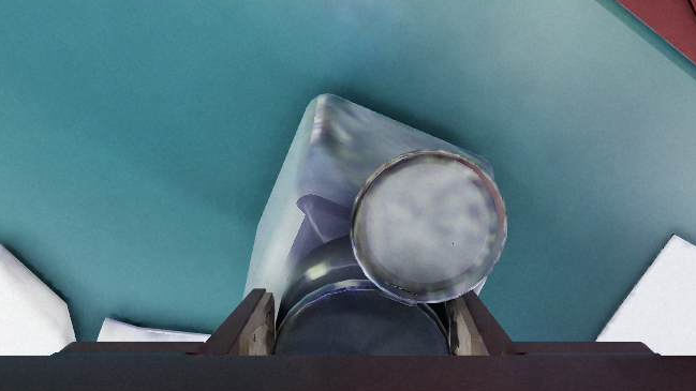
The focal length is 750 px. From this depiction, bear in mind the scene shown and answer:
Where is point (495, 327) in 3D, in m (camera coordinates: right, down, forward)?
(0.032, 0.029, 0.164)

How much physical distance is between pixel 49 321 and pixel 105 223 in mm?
44

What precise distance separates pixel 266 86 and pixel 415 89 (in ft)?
0.176

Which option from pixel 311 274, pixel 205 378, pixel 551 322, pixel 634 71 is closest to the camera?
pixel 205 378

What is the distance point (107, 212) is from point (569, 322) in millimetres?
188

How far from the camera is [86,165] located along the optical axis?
285mm

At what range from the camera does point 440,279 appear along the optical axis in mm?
172

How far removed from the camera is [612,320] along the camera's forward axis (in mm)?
301

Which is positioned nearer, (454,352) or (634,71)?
(454,352)

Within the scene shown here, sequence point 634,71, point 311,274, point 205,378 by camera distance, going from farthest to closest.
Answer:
point 634,71 → point 311,274 → point 205,378

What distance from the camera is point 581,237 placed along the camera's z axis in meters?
0.290

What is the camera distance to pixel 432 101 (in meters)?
0.272

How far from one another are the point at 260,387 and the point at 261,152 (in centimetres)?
18.2

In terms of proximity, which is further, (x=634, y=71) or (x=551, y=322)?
(x=551, y=322)

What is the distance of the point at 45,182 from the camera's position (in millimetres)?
288

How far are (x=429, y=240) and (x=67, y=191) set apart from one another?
0.172m

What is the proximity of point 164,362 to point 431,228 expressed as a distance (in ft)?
0.241

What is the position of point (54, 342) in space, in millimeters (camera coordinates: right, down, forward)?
(-113, 57, 296)

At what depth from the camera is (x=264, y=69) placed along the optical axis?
0.270 metres

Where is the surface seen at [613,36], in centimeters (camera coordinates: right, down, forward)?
(9.4, -5.6, 26.2)

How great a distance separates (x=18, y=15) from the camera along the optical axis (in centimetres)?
26.5

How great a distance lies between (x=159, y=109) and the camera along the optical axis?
27.6cm
